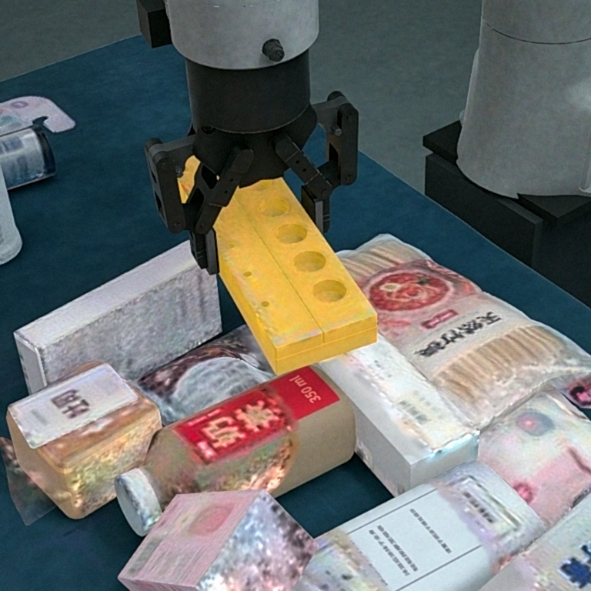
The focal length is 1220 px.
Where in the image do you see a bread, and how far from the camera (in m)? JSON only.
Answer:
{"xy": [71, 459], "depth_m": 0.761}

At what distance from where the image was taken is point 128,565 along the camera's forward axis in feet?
2.325

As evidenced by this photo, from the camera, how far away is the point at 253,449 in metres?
0.755

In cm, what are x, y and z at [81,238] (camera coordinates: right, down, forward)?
(-18.2, -4.8, 103.5)

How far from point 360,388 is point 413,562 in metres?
0.140

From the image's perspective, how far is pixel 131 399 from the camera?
79.8 centimetres

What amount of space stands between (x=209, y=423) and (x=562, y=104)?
43.0cm

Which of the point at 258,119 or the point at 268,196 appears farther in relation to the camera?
the point at 268,196

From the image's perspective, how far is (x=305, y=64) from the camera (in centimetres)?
72.5

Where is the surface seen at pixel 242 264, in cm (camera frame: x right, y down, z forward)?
(-3.4, -2.0, 79.1)

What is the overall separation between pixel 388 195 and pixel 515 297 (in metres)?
0.173

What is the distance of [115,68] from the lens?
1.270 m

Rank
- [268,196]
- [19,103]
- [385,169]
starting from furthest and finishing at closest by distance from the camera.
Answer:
[19,103]
[385,169]
[268,196]

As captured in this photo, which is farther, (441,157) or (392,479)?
(441,157)

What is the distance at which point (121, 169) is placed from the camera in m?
1.117

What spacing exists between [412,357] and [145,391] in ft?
0.631

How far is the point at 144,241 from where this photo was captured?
1028mm

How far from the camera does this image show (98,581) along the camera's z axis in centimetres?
75.1

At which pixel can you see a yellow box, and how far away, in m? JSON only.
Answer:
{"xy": [258, 239], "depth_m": 0.810}
